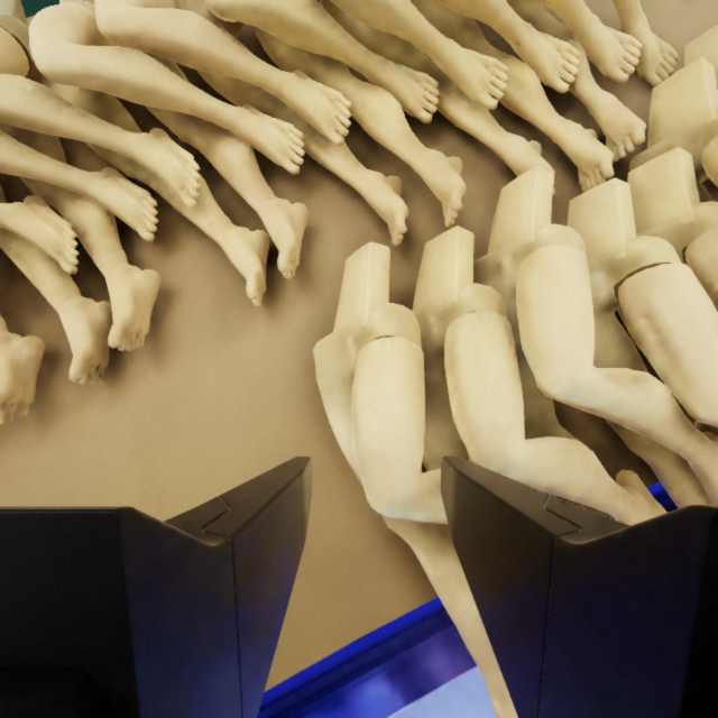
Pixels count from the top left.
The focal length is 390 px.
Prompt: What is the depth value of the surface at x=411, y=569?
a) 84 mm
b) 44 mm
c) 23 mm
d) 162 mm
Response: d

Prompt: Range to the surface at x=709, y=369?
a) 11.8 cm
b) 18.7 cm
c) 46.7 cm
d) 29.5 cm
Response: a

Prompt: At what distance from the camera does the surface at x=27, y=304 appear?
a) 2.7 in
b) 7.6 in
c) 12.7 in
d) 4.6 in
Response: b

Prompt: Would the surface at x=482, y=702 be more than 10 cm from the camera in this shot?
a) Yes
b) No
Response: a

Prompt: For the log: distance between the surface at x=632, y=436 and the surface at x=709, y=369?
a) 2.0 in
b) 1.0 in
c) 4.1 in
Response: a

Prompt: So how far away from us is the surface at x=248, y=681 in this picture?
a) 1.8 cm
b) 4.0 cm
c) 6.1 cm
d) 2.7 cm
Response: c

